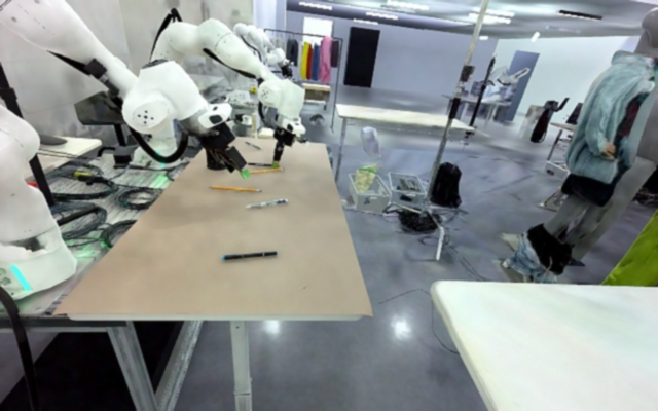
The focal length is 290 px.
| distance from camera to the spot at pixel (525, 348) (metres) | 0.58 |
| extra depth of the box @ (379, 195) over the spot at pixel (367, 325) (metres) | 1.13 |
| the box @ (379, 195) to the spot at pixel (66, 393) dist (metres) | 2.40 |
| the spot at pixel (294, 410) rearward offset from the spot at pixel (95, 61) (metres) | 0.59 |
